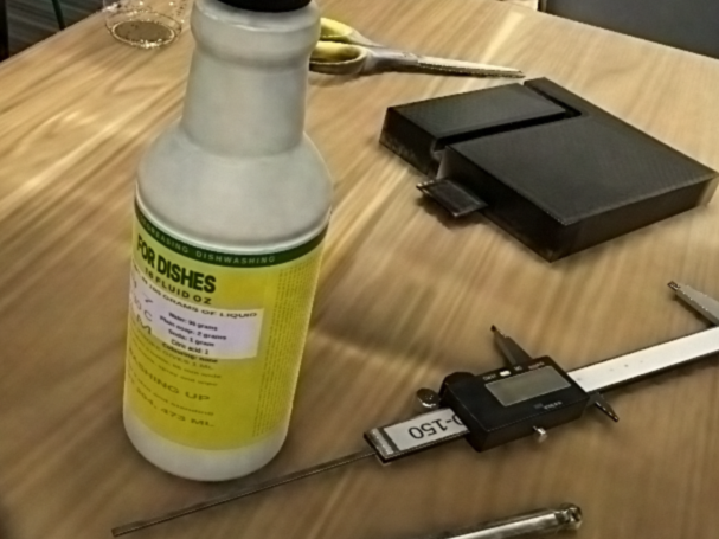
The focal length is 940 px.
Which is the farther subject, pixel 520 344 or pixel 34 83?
pixel 34 83

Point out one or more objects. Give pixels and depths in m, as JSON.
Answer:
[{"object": "flat black box", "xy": [565, 186], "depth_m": 0.564}, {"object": "white spray bottle", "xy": [190, 382], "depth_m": 0.332}]

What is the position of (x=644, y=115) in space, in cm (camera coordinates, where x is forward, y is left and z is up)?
(73.4, -20.7, 11.4)

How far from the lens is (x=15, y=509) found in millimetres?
335

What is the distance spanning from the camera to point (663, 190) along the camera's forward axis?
0.588 m

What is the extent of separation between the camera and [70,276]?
450mm

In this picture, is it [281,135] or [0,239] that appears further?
[0,239]

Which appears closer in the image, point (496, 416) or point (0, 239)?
point (496, 416)

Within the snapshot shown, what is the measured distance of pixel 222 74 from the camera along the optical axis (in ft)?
0.920

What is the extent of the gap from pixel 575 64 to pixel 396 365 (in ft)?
1.424

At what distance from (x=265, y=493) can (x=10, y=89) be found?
0.359 metres

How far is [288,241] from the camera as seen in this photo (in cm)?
30.5

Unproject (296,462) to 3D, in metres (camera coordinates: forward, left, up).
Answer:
(0.385, 0.026, -0.079)

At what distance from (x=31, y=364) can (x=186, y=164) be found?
15.4 cm

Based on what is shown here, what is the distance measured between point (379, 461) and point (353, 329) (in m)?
0.085

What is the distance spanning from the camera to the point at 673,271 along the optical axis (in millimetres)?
562

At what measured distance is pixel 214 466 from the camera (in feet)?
1.176

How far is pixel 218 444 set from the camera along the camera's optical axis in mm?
352
